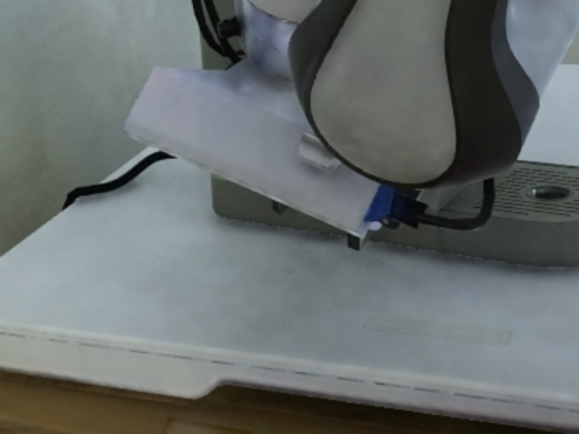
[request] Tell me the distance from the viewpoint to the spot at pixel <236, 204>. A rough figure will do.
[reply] 0.92 meters.
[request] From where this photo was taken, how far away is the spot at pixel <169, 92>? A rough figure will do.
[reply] 0.68 meters.
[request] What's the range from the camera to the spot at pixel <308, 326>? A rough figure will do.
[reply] 0.77 meters.
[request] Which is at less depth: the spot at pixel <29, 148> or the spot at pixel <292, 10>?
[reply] The spot at pixel <292, 10>.
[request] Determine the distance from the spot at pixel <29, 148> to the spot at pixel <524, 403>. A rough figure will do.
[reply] 0.72 meters.
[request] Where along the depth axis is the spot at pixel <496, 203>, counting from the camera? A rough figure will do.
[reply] 0.85 meters.
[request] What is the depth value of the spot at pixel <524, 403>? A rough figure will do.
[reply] 0.70 meters.
